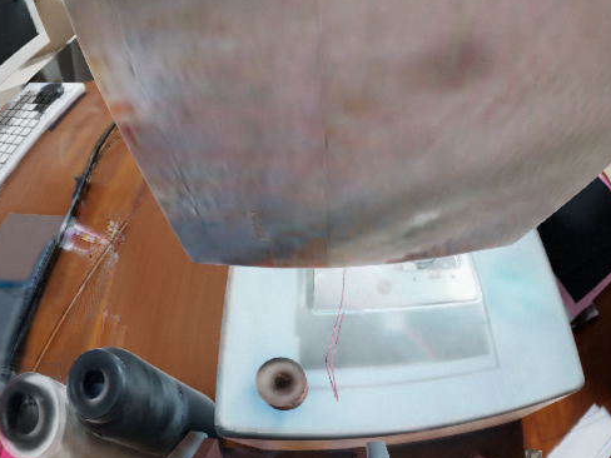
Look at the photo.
range to the point at <43, 404> (cm): 11.5
the point at <241, 48> distance to camera (cm): 4.5
farthest of the point at <178, 454> and the point at <311, 412>: point at <311, 412>
camera proximity the point at <435, 397> vs the point at <584, 250>: point at <435, 397>
distance the point at <470, 354> to the point at <178, 454> (cm): 12.5
depth to the point at <470, 354> (cm): 14.1
the point at <311, 412> → the point at <43, 404> length (cm): 11.5
